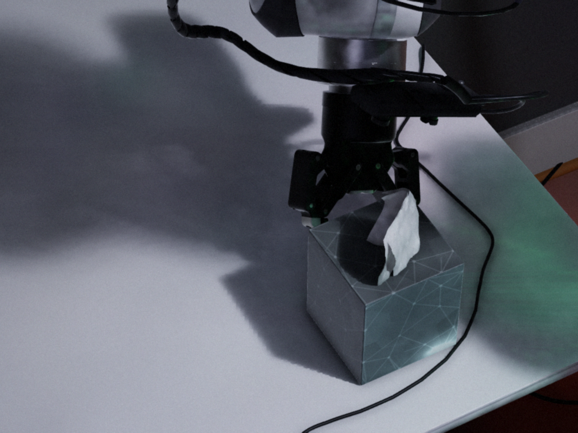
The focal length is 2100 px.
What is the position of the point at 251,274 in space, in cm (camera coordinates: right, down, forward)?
(-3.9, 6.0, 216.0)

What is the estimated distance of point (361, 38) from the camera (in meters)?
2.057

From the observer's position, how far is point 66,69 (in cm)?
236.4

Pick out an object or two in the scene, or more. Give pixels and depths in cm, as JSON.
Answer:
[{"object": "blue gray tissue box", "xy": [410, 309], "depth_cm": 201.4}]

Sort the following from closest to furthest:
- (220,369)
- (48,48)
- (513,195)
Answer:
(220,369)
(513,195)
(48,48)

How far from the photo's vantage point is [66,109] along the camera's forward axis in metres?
2.321

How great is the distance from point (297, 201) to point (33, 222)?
12.14 inches

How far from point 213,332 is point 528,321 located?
1.044 feet

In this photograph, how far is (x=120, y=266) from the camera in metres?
2.166

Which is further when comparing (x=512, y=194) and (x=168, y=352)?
(x=512, y=194)

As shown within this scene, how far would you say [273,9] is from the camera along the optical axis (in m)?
1.954

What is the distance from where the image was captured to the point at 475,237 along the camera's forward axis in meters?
2.196

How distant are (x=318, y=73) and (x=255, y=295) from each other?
269mm

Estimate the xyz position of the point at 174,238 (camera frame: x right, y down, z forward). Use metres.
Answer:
(-0.120, 0.023, 2.193)

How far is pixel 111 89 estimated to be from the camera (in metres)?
2.343

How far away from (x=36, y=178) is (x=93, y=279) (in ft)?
0.519

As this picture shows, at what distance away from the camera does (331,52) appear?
207.1cm

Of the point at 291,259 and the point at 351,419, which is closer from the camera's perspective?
the point at 351,419
